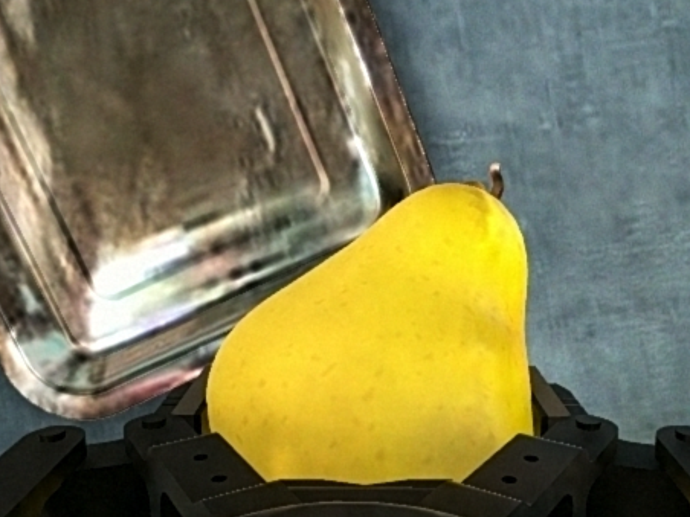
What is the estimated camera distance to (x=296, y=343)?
0.494 feet

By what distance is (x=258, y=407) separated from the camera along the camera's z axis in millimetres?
148

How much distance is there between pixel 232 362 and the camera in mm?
159

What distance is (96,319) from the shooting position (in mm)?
309

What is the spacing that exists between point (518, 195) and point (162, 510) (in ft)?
0.669

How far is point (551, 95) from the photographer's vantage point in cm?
28.8

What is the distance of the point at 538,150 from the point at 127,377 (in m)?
0.184

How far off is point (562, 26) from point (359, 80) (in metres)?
0.082

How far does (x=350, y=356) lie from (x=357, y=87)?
0.519 ft

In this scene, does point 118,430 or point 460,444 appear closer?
point 460,444

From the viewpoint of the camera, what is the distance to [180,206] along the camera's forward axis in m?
0.300

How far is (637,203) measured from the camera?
293 mm

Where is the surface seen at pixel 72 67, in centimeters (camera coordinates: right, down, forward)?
(-10.4, -7.3, 29.3)

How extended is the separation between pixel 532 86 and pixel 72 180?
0.601 ft

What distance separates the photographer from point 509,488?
0.114 meters

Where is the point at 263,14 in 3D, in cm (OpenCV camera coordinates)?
(-3.1, -9.3, 28.7)

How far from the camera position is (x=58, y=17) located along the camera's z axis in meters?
0.290

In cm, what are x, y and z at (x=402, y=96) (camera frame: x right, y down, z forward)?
(2.1, -5.9, 27.4)

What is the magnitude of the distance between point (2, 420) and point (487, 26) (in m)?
0.254
